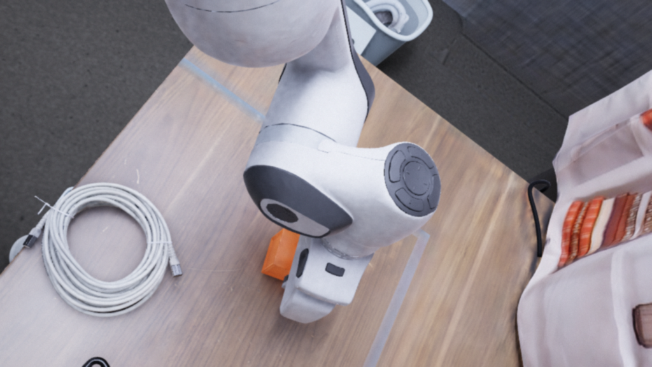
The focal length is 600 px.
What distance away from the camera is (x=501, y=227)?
103.0cm

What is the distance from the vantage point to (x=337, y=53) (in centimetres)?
54.4

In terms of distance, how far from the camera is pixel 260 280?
828 millimetres

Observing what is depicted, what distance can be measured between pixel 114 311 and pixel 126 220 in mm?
117

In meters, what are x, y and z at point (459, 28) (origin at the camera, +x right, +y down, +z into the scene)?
(0.535, -0.619, 2.423)

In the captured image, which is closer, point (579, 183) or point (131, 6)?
point (579, 183)

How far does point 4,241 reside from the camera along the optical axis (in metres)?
1.508

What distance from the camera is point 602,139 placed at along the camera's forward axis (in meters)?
1.029

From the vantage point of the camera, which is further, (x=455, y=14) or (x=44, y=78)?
(x=455, y=14)

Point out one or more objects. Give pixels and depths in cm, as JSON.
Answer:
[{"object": "white ethernet cable", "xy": [151, 222], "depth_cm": 77.2}]

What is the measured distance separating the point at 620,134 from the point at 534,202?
0.182m

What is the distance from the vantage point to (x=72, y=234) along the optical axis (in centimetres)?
75.0

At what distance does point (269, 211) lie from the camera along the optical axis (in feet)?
1.884

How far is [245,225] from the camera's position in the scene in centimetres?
84.6

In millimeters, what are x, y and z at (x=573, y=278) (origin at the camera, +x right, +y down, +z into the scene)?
(358, 138, 876)

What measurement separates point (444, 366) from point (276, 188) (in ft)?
1.630

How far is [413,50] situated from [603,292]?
160.5 cm

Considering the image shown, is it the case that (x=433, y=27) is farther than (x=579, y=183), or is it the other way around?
(x=433, y=27)
